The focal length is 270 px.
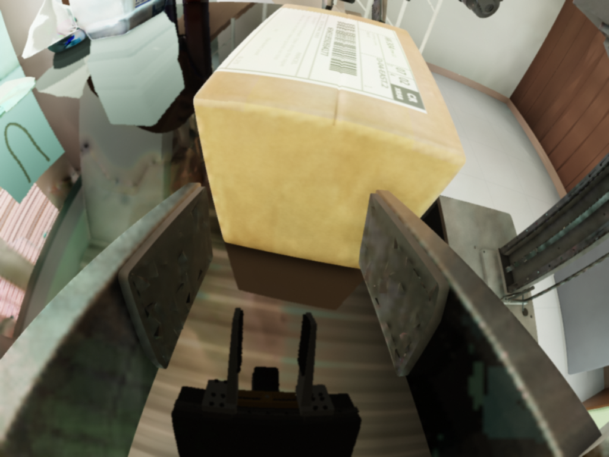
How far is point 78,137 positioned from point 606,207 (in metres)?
0.863

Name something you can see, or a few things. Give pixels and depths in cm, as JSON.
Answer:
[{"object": "crumpled packaging", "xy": [72, 26], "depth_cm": 24.3}, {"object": "crumpled tissue paper", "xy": [31, 86], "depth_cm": 21.7}, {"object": "cardboard parcel box", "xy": [339, 81], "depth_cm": 8.2}]

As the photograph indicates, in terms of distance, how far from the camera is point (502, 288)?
637mm

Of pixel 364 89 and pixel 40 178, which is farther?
pixel 40 178

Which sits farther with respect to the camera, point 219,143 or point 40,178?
point 40,178

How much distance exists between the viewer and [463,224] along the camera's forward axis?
0.755 m

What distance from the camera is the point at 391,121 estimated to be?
0.239 ft

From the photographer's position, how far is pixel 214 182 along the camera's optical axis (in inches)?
3.97

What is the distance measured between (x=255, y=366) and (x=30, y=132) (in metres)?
0.325

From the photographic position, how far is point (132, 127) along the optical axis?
184 mm

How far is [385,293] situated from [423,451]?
0.378 feet

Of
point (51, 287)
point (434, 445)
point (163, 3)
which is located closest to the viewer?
point (434, 445)

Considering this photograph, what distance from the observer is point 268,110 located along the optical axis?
70mm

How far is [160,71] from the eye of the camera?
0.233 meters

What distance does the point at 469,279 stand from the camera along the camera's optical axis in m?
0.037

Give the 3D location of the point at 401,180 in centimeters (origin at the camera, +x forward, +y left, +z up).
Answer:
(8.3, -3.2, 1.6)

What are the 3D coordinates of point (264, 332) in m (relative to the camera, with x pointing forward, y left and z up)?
(0.123, 0.019, -0.050)

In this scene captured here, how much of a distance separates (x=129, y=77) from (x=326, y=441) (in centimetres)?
35.8
